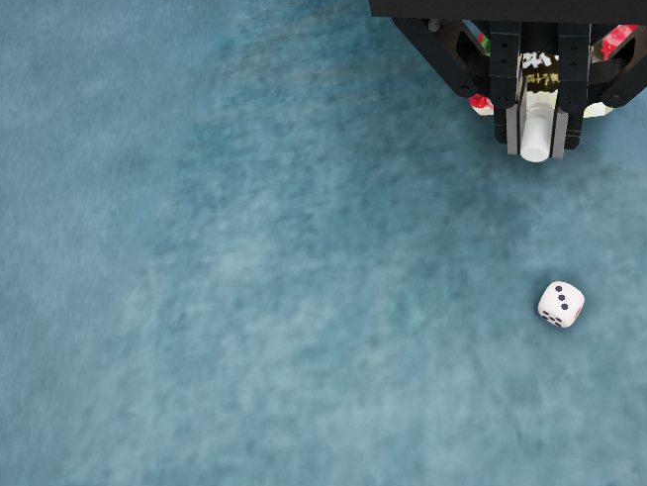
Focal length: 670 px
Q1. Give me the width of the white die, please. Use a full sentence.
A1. To fit around the white die, the fingers should spread 2.0 centimetres.

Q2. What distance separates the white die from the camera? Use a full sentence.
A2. The distance between the lens and the white die is 33.0 centimetres.

